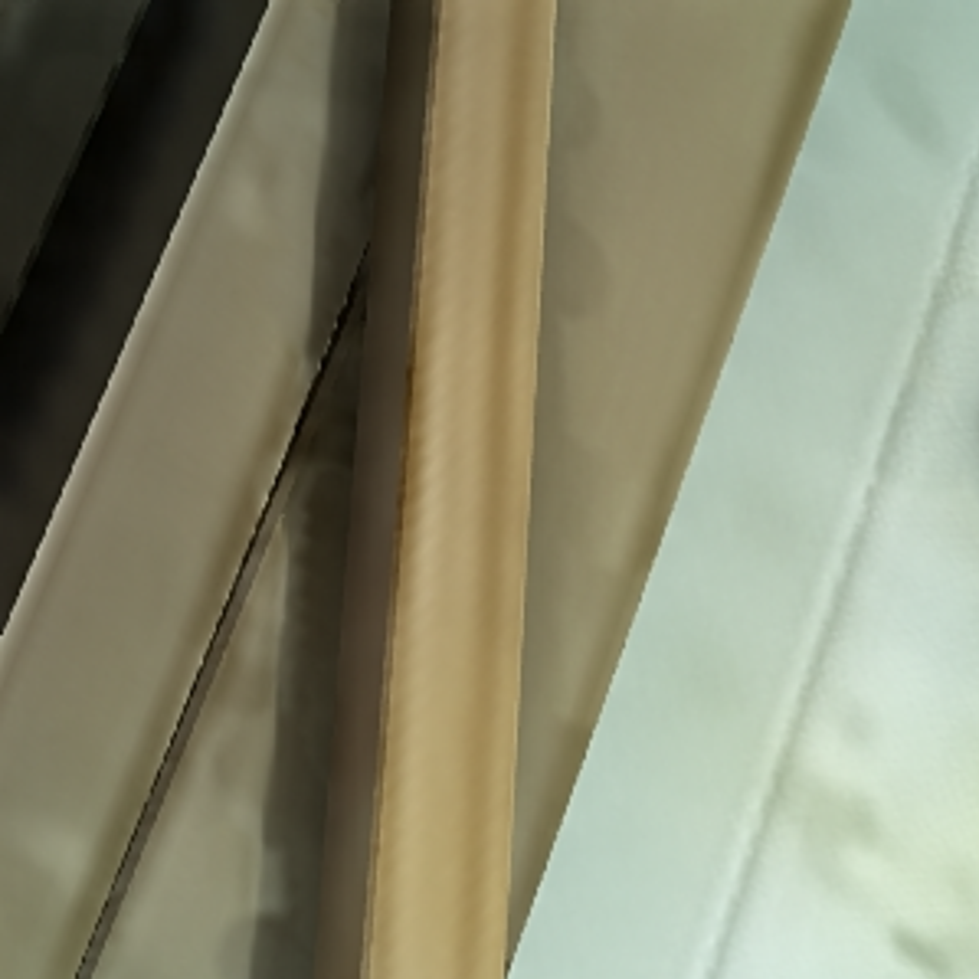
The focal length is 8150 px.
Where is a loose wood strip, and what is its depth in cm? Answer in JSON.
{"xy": [466, 325], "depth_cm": 68.4}
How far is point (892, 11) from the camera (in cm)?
87.5
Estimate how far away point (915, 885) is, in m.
0.809
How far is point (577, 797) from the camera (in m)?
0.794
